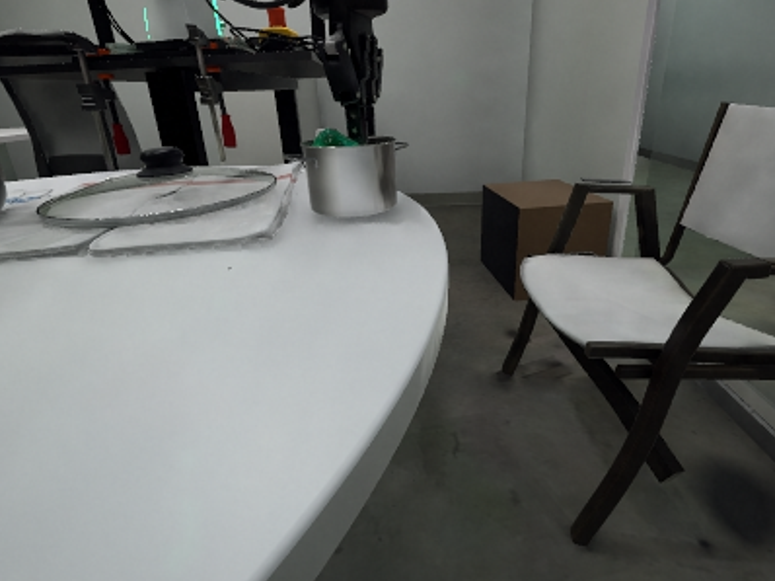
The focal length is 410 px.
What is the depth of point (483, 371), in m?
1.24
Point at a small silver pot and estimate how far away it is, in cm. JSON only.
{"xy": [361, 186], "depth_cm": 38.0}
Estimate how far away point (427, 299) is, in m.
0.23
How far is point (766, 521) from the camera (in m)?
0.79
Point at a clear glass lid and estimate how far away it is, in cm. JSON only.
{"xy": [170, 188], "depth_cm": 41.8}
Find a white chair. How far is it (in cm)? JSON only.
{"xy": [750, 182], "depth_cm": 89.5}
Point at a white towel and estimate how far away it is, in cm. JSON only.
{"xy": [10, 236], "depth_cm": 35.8}
